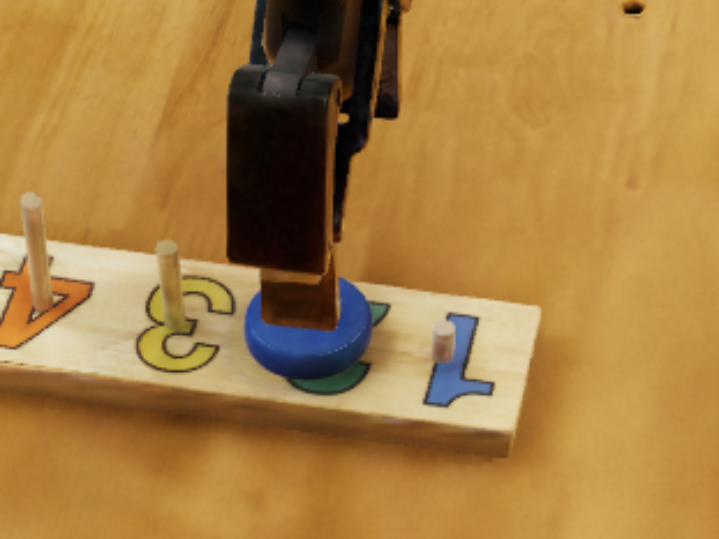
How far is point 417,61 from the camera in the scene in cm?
119.6

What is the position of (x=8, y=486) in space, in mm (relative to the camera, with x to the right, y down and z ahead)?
(-102, 63, 1059)

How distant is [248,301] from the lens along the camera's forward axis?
3.600 ft

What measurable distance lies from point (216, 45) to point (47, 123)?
66 millimetres

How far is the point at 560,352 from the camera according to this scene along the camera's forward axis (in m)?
1.10

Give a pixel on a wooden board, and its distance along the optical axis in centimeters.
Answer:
(93, 338), 108.6 centimeters

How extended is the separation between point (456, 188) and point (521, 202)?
0.02m

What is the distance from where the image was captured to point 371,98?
3.223ft

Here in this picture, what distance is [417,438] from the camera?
106.6 cm

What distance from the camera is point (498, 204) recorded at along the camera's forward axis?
1146 mm

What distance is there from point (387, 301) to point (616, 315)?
0.07 meters

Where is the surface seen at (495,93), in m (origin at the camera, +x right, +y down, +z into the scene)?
(0.045, -0.058, 1.184)

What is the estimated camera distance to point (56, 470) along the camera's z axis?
41.89 inches

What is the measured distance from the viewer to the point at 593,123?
46.20 inches

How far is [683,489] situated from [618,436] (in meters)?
0.03
